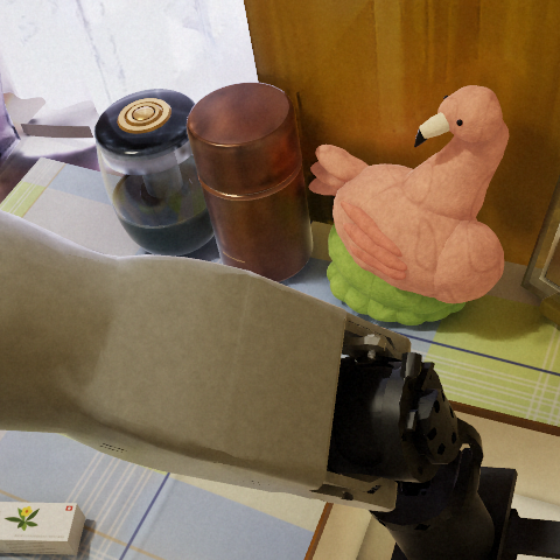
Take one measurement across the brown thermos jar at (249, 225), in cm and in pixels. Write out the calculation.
Real span ≈ 10.2 cm
Opposite edges: (213, 232), (309, 214)
Span in pixels = √((309 − 213)² + (232 − 214)²) = 98 px
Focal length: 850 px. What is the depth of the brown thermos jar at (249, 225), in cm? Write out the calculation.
Distance from the camera = focal length × real span / span in pixels = 850 × 10.2 / 98 = 88.5 cm
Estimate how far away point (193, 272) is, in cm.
38.8
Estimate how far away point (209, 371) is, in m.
0.38
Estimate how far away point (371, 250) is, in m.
0.79
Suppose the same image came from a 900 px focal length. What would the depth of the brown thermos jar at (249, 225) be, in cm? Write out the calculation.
Distance from the camera = focal length × real span / span in pixels = 900 × 10.2 / 98 = 93.7 cm
